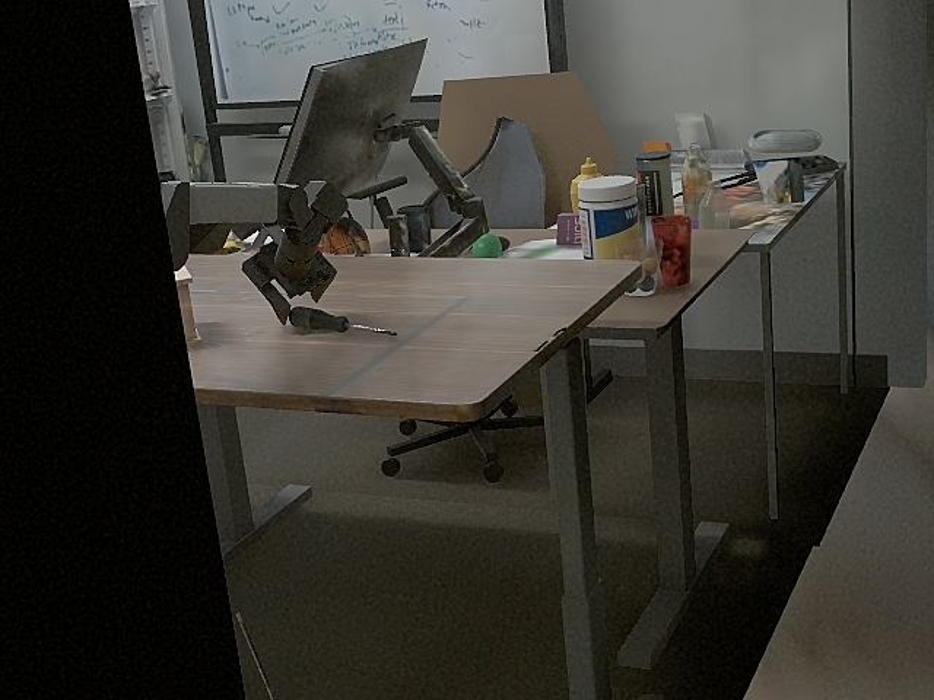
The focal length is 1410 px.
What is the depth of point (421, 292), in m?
2.412
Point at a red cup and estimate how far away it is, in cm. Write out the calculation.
Location: (673, 255)
Edges: (671, 214), (671, 285)
Size in pixels = 285 - 214 = 71 px
Real size ≈ 14.3 cm
Depth = focal length * real size / size in pixels = 1410 * 14.3 / 71 = 284.0 cm
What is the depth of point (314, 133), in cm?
287.3
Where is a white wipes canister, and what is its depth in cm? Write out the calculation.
Location: (613, 201)
Edges: (579, 220), (639, 215)
Size in pixels = sqrt((639 - 579)^2 + (220 - 215)^2) = 60 px
Real size ≈ 11.9 cm
Depth = focal length * real size / size in pixels = 1410 * 11.9 / 60 = 279.6 cm
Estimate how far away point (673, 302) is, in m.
2.674
